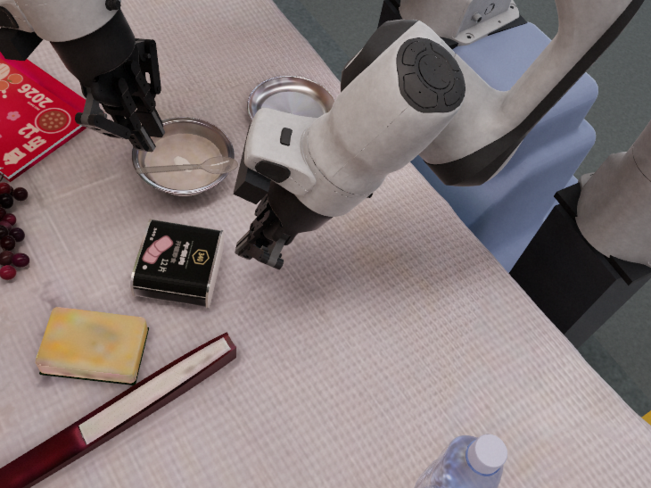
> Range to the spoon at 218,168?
91.3 centimeters
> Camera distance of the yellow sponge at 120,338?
77.5 centimeters
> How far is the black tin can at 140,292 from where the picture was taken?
81.6 centimeters
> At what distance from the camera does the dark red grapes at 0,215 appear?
85.4 centimeters
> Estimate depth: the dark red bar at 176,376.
76.7 centimeters
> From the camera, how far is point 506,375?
84.5 centimeters
